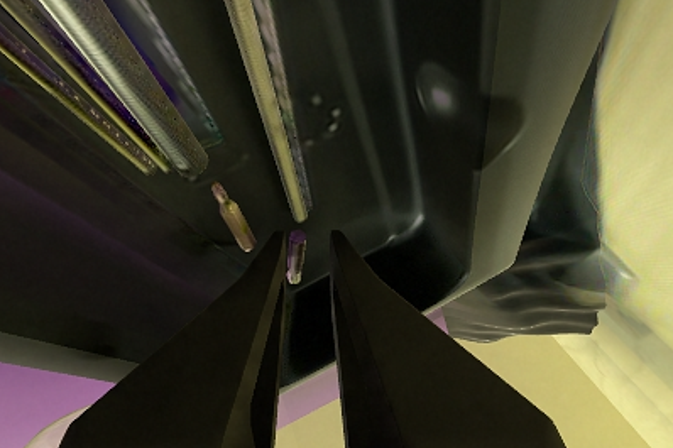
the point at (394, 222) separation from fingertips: 0.039 meters.
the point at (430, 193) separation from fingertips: 0.043 meters.
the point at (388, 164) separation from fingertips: 0.035 meters.
